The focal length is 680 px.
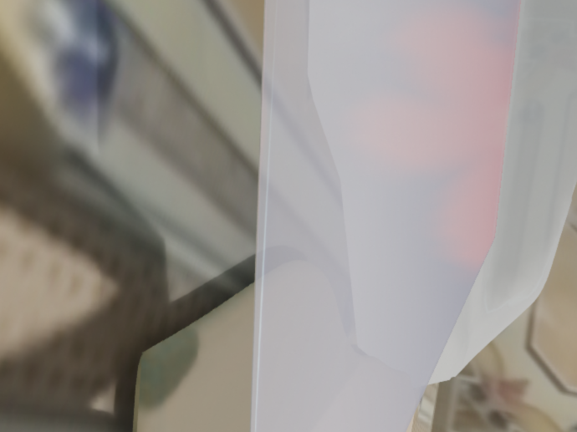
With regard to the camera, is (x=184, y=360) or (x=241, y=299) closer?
(x=184, y=360)

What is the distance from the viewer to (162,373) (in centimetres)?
10.9

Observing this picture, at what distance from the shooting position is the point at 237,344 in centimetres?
13.5

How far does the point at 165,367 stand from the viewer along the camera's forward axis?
0.360 feet

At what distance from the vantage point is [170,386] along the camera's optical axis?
111mm

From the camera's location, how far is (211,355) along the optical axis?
12.4cm

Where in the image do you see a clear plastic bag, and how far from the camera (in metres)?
(373,223), 0.140 metres

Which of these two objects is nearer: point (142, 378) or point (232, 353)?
point (142, 378)

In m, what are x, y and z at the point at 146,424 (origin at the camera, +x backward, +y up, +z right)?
(-0.107, -0.034, -0.023)

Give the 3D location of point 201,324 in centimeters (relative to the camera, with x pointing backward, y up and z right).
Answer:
(-12.2, -2.0, -1.6)

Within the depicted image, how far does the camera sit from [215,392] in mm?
127

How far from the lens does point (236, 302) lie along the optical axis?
13.5 centimetres

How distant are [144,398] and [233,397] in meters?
0.032

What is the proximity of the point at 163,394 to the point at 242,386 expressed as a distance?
0.107 ft

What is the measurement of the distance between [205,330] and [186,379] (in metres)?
0.010

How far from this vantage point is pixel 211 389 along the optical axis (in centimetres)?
12.6
